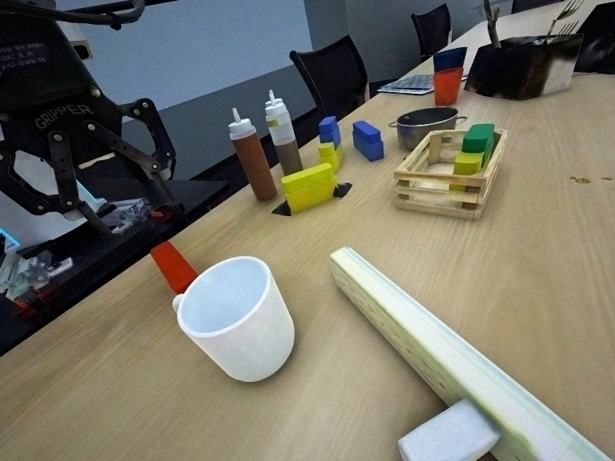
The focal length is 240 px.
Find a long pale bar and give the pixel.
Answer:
(378,298)

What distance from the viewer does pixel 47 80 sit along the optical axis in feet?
0.583

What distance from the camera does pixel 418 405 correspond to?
0.593 ft

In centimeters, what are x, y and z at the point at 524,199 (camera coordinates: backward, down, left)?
(-32.6, -4.1, -29.2)

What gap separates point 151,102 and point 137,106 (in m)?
0.014

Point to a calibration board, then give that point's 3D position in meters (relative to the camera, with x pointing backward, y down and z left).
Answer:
(420, 80), at (-1.027, -0.635, -0.476)

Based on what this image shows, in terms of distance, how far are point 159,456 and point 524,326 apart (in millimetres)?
317

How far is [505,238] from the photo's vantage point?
282 mm

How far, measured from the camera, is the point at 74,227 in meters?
0.481

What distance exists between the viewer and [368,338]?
229 mm

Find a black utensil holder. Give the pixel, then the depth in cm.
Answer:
(494, 71), 66.2 cm

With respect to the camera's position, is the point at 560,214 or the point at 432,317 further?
the point at 560,214

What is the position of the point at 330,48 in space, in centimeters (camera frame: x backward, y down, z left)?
(-113.8, -85.4, -10.7)

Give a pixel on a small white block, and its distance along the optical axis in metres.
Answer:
[477,436], 0.130 metres

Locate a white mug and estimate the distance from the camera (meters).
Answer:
(213, 314), 0.234 meters

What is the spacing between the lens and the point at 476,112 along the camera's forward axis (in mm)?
619

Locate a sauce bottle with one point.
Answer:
(290, 147)

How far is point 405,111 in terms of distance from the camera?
76.9cm

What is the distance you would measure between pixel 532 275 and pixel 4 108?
46.6cm

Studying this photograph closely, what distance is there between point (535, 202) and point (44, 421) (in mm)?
608

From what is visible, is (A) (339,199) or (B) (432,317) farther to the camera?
(A) (339,199)

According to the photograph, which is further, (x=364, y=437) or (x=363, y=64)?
(x=363, y=64)

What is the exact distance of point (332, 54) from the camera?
1.152 metres
